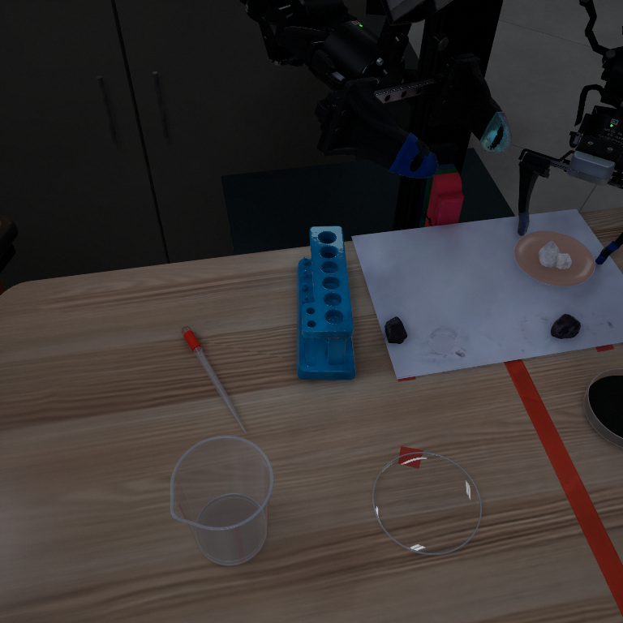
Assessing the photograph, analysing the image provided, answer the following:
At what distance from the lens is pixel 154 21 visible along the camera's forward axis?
1.174m

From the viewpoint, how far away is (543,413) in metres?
0.653

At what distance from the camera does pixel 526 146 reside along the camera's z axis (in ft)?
7.258

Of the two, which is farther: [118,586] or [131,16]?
[131,16]

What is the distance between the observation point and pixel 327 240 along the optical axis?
730 millimetres

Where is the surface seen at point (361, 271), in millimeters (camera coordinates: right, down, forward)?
(58, -47, 777)

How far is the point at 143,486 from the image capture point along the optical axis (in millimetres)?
598

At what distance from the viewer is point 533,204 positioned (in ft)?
6.617

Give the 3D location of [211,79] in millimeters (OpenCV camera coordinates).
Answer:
(-192, -444, 1276)

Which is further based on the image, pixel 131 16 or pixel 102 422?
pixel 131 16

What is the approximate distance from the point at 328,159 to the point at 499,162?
0.907 metres

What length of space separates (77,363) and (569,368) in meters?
0.509

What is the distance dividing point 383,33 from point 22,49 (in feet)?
2.967

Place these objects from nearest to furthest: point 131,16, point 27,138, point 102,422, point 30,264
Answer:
point 102,422, point 131,16, point 27,138, point 30,264

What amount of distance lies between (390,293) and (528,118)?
182.8 centimetres

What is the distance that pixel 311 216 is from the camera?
117.6 cm

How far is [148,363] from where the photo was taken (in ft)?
2.254
